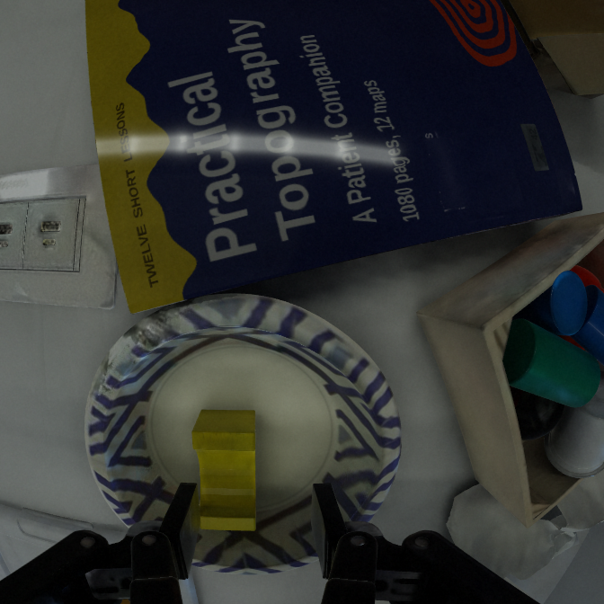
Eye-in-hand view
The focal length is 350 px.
The gripper should point straight at the spot at pixel (48, 511). How far must it move in each in-plane direction? Reply in plain English.
=> Approximately 151 millimeters to the left and 69 millimeters down.
In this wrist-cam shot, is the yellow arch right of the fingers? (yes/no)
=> no
The spot at pixel (61, 471): still ahead of the fingertips after they advance 40 millimeters in the direction they face? (yes/no)
=> yes
How much more must the gripper move forward for its fingers to be level with the spot at pixel (48, 511)? Reply in plain English.
=> About 57 millimeters.
